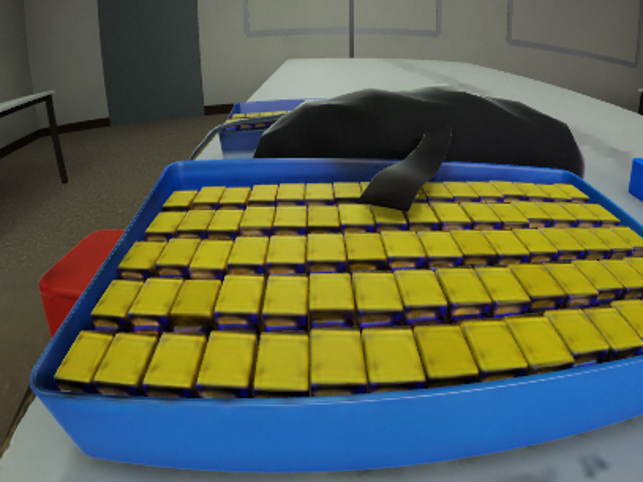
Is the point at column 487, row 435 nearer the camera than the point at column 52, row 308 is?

yes

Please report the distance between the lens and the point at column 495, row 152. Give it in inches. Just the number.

12.3

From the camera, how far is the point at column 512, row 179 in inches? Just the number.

11.6

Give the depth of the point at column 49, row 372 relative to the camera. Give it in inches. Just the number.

4.9

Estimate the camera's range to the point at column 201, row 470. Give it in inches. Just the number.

5.2

